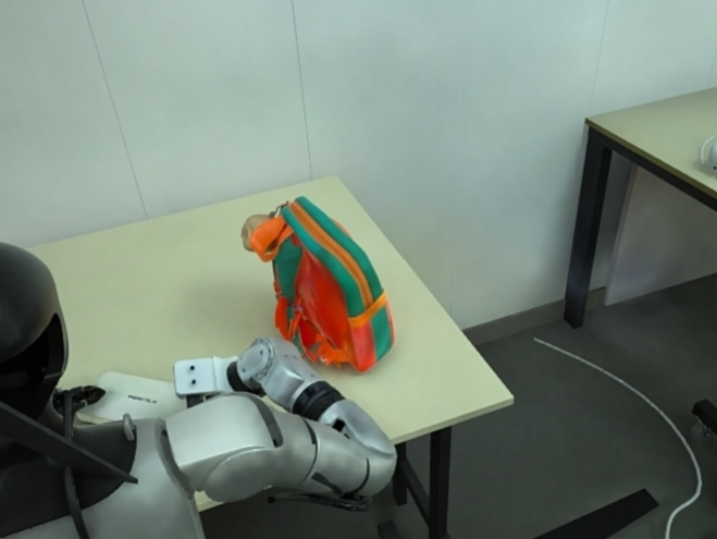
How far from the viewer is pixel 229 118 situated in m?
1.388

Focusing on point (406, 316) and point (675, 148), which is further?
point (675, 148)

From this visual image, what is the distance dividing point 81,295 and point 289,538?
32.10 inches

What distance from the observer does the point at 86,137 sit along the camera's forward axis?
129.7 cm

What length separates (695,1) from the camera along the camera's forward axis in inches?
66.17

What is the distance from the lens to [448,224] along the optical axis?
1.790 meters

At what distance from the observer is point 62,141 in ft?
4.210

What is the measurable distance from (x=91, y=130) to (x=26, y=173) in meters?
0.166

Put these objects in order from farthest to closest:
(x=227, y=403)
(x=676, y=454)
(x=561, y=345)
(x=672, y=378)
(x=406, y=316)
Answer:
(x=561, y=345) → (x=672, y=378) → (x=676, y=454) → (x=406, y=316) → (x=227, y=403)

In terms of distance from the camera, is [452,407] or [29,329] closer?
[29,329]

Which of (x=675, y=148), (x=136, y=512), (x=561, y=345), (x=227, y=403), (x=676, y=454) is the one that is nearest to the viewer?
(x=136, y=512)

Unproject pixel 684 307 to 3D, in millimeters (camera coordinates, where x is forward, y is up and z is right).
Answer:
(2204, -132, 1127)

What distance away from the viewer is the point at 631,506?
5.261 feet

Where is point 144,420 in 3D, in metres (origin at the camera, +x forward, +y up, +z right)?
(0.539, -0.132, -0.187)

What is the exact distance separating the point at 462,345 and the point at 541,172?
0.933 meters

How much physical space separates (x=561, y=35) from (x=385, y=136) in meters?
0.511

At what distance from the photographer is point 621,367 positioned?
1.992 metres

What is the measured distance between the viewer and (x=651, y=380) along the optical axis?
1.942 m

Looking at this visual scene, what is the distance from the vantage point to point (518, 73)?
160.1 cm

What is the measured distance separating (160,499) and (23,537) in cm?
9.8

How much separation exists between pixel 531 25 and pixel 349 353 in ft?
3.339

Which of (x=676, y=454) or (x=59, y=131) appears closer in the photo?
(x=59, y=131)

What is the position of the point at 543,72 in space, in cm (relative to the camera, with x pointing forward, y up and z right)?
(162.7, 50.6, 47.5)
